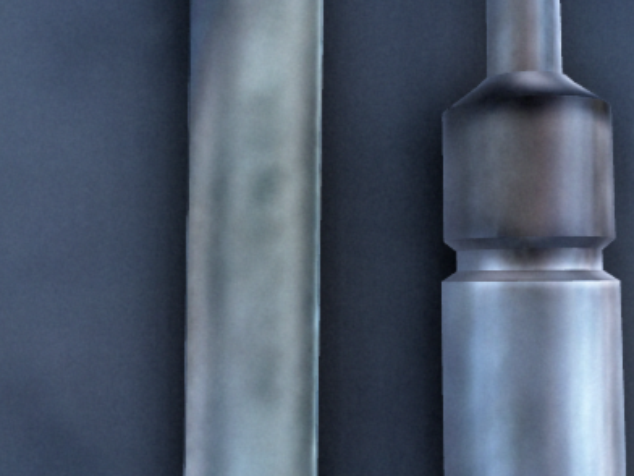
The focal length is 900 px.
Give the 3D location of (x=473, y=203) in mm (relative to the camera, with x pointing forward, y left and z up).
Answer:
(80, -14, 3)

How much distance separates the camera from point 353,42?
0.308 ft

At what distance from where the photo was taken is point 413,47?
0.309 ft

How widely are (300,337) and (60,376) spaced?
2.5 centimetres

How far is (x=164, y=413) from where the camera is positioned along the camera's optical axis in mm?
91

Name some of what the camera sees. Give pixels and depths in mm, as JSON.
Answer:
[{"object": "grey socket wrench", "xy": [539, 175], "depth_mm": 77}]

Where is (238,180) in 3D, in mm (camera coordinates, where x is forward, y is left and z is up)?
(85, 7, 5)

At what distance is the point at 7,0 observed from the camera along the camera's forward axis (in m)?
0.092

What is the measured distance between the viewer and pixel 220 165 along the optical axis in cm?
8.5

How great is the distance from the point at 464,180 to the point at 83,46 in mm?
42

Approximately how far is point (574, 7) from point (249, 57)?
0.036 meters

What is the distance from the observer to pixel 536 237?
0.253ft

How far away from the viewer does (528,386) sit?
7.6 centimetres

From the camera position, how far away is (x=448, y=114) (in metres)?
0.084
